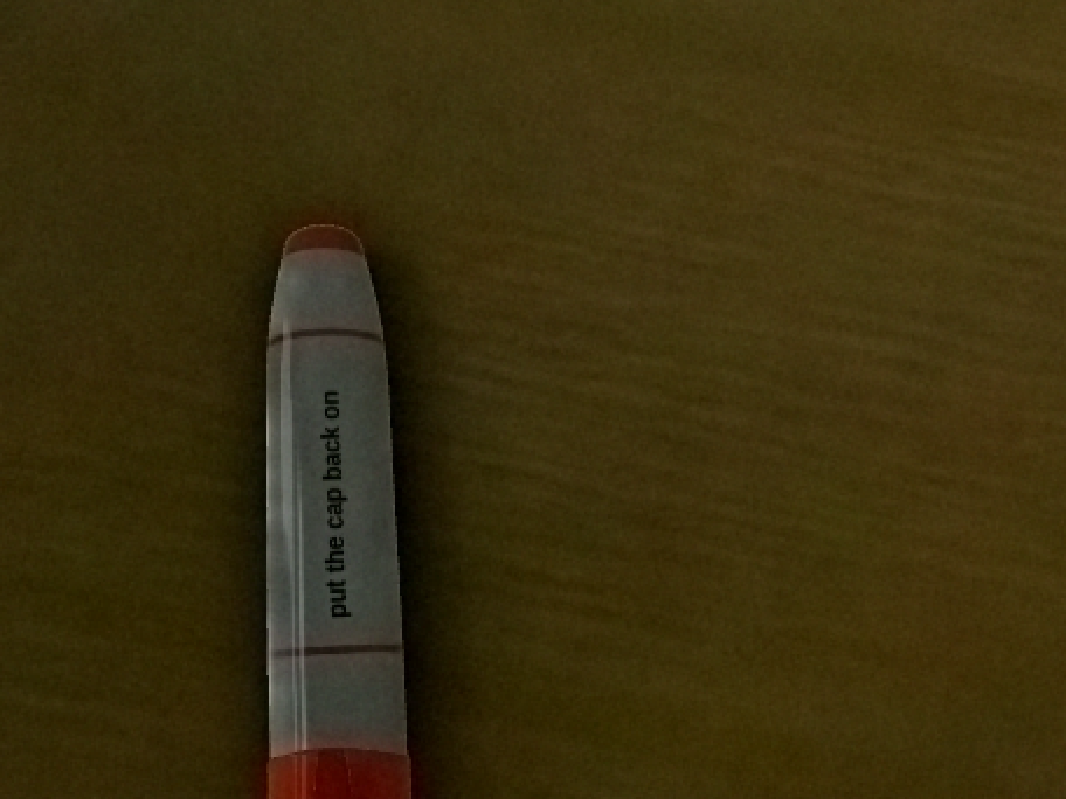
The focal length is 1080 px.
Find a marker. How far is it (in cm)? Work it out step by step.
Position in the image: (316, 456)
Edges: (330, 224), (338, 747)
Apparent size = sqrt((338 - 330)^2 + (747 - 224)^2) = 523 px
True size: about 8.5 cm
Distance = focal length * true size / apparent size = 1080 * 8.5 / 523 = 17.6 cm
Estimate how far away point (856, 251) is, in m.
0.19
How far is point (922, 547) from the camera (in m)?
0.18
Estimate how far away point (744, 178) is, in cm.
19.0
